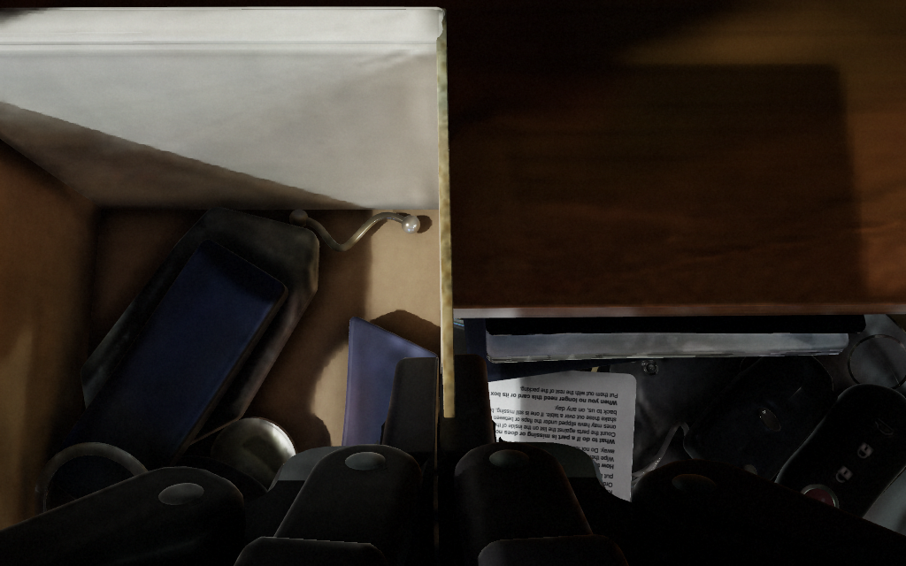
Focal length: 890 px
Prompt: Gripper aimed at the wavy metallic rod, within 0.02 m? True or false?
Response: False.

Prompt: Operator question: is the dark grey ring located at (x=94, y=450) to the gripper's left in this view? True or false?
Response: True.

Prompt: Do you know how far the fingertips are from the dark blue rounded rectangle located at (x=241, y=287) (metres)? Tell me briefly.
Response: 0.06 m, roughly.

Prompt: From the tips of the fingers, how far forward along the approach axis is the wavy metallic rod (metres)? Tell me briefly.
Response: 0.06 m.

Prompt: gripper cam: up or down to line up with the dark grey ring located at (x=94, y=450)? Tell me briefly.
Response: It's down.

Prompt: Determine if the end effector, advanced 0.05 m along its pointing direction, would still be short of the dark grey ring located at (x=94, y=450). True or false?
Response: False.

